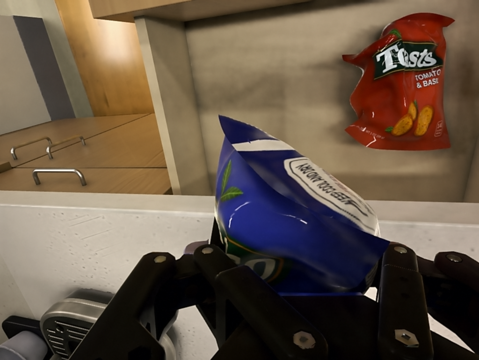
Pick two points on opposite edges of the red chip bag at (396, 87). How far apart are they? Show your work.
Actual size ~ 13.4 cm
Edge pixels: (394, 149), (399, 18)
Size in the image = sqrt((399 - 394)**2 + (149 - 18)**2) = 131 px
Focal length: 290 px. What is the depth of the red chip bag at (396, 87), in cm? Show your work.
Depth = focal length * actual size / size in the image = 290 * 13.4 / 131 = 29.7 cm
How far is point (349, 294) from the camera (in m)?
0.10
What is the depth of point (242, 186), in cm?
11.9
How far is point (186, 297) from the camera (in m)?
0.11
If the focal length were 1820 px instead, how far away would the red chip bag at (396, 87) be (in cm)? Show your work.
Depth = focal length * actual size / size in the image = 1820 * 13.4 / 131 = 186.2 cm
